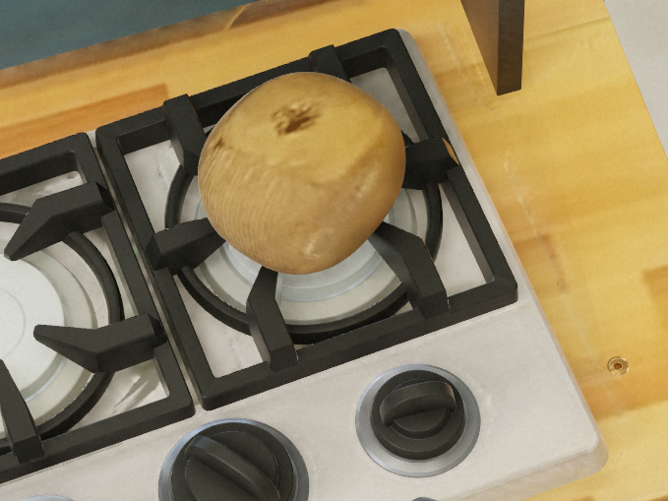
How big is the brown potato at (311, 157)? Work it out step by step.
Actual span ≈ 8.3 cm
Opposite edges: (234, 248), (367, 92)
Span in the image = sqrt((367 - 234)^2 + (248 - 92)^2) = 205 px
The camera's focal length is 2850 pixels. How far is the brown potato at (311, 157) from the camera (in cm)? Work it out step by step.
Depth = focal length * actual span / span in the image = 2850 * 8.3 / 205 = 115.4 cm
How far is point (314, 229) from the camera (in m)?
1.13
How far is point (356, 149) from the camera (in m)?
1.13
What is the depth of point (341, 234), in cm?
113.3
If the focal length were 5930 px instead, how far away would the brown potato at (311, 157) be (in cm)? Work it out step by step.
Depth = focal length * actual span / span in the image = 5930 * 8.3 / 205 = 240.1 cm
